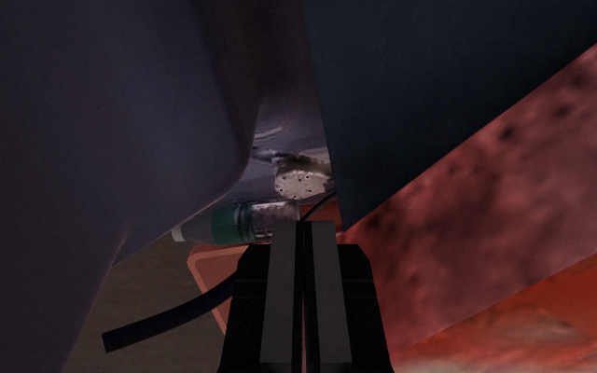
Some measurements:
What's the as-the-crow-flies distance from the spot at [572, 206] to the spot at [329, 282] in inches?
Measured point to point, the spot at [572, 206] and the spot at [329, 282] are 1.8 inches apart.

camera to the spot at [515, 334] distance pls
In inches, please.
The distance from the camera to the spot at [515, 334] is 3.4 inches.

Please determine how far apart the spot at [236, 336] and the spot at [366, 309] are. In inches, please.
Measured in 3D, the distance from the spot at [236, 336] to the spot at [366, 309] is 1.0 inches.

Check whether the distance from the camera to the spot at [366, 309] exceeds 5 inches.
No.

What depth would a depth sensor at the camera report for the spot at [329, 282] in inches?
As far as I can tell, the spot at [329, 282] is 3.3 inches from the camera.

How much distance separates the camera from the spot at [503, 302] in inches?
The distance between the lens and the spot at [503, 302] is 3.2 inches.

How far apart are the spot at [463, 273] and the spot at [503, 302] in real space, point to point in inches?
Between the spot at [463, 273] and the spot at [503, 302], the distance is 0.4 inches.

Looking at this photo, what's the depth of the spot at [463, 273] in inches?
The distance from the camera to the spot at [463, 273] comes out to 3.5 inches.

